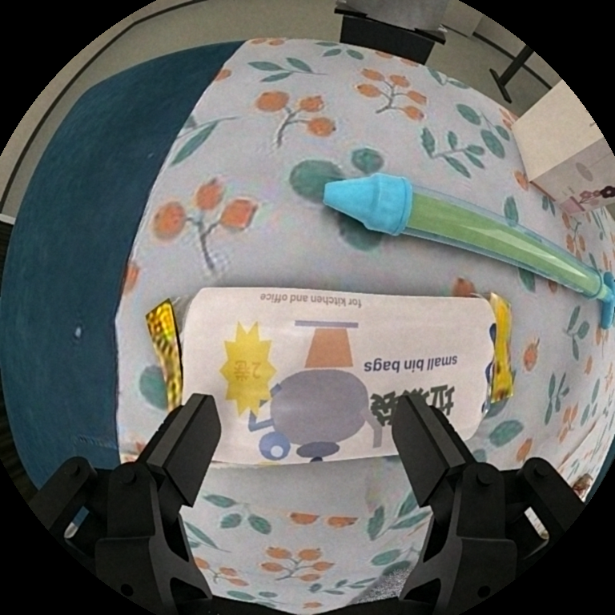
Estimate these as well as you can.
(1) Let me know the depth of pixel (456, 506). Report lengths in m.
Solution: ~0.031m
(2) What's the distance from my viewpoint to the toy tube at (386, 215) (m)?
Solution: ~0.104m
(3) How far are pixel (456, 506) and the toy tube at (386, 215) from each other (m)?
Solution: ~0.114m
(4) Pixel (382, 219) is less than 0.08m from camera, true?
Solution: no
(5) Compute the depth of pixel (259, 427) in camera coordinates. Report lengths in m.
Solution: ~0.097m
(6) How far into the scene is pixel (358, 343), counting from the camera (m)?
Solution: ~0.099m
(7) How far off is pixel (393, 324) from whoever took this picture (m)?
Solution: ~0.100m
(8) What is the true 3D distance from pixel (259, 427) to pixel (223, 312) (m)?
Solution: ~0.055m
